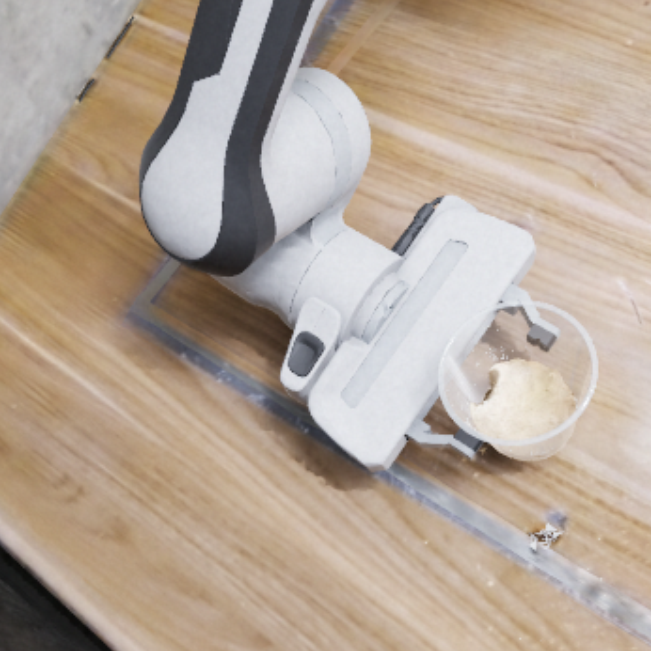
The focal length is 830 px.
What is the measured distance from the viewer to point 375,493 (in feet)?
2.155

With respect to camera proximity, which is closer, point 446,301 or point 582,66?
point 446,301

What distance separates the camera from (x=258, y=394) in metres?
0.720

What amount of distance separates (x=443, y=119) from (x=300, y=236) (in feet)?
0.693

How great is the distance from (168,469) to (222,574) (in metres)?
0.110

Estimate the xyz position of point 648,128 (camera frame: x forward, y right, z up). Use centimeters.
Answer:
(70.4, 24.4, 14.5)

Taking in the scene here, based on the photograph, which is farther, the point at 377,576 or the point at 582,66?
the point at 582,66

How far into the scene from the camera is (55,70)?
0.880 meters

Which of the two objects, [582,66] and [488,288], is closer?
[488,288]

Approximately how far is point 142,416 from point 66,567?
0.508ft

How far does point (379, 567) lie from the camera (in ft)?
2.080

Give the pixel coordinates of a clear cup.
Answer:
(461, 358)

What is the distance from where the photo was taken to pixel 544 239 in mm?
695

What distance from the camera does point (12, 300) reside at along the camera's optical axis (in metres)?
0.846

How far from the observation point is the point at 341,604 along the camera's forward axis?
2.070 feet

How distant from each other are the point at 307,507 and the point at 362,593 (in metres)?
0.084

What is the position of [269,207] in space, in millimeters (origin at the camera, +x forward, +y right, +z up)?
(529, -36, 70)

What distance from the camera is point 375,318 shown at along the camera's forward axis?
23.97 inches
